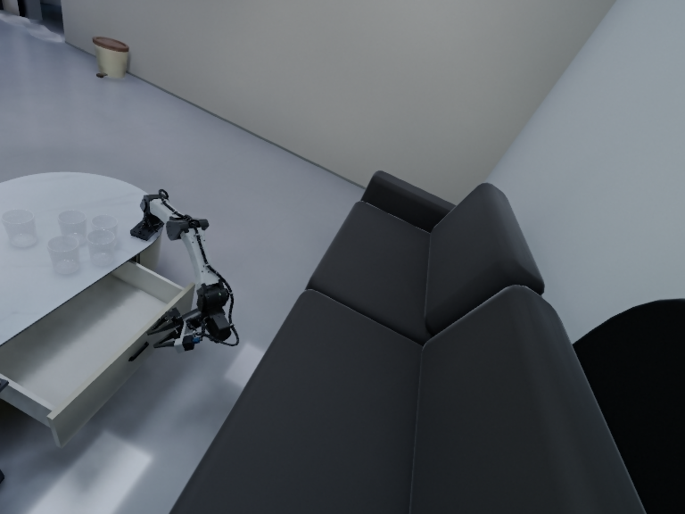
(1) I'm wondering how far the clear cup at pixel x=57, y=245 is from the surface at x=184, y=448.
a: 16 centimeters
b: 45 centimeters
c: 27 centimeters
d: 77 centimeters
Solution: d
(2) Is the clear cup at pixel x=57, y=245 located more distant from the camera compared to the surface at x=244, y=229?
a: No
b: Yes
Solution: a
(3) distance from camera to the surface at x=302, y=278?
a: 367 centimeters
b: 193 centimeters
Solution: b
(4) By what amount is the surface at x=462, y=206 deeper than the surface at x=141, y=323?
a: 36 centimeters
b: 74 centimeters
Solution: b
